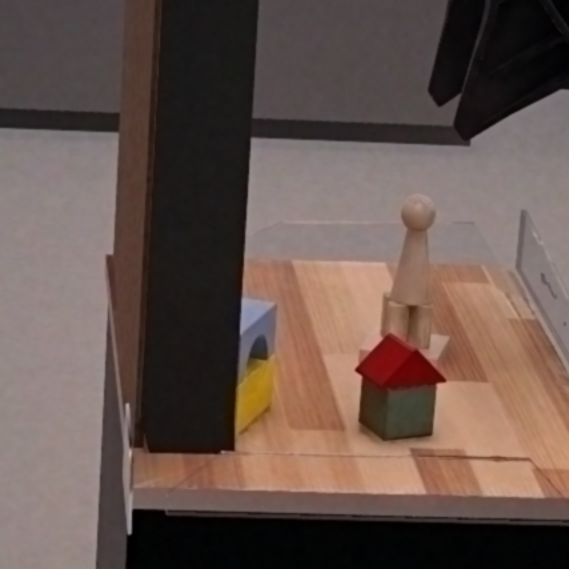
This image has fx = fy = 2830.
**Question:** How much distance lies between the surface at column 397, row 343 and the green block located at column 381, row 415, point to point?
[A] 2 cm
[B] 8 cm
[C] 4 cm
[D] 1 cm
**Answer:** C

**Question:** I'd like the distance from the camera to the red triangular roof block located at column 391, row 359.
[A] 146 cm
[B] 315 cm
**Answer:** A

**Question:** Which is nearest the camera out of the green block located at column 381, row 415 and the surface at column 249, row 289?
[A] the green block located at column 381, row 415
[B] the surface at column 249, row 289
**Answer:** A

